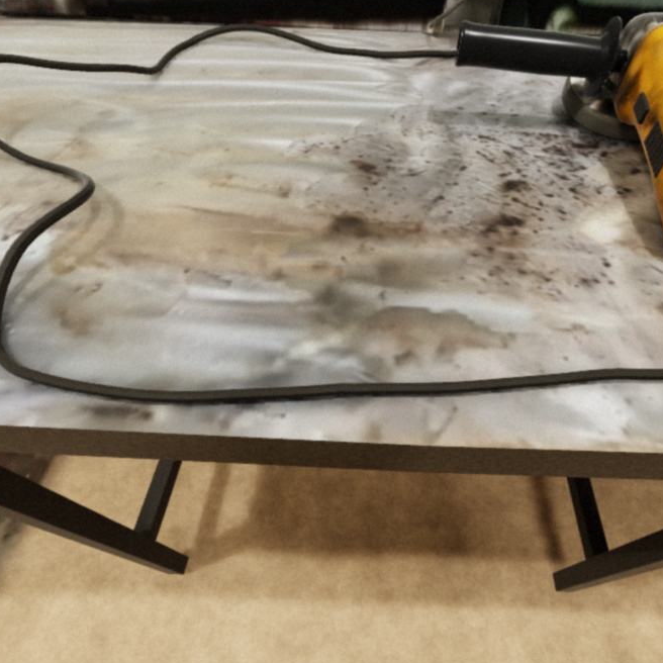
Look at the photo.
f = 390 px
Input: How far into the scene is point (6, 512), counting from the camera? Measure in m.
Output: 0.585 m
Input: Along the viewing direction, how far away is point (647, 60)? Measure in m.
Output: 0.347 m
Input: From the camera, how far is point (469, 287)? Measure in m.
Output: 0.284 m
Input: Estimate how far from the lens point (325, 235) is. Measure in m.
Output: 0.338 m
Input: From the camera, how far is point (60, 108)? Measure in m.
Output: 0.524 m
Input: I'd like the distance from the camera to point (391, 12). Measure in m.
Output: 0.643 m
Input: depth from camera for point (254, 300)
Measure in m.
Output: 0.293 m
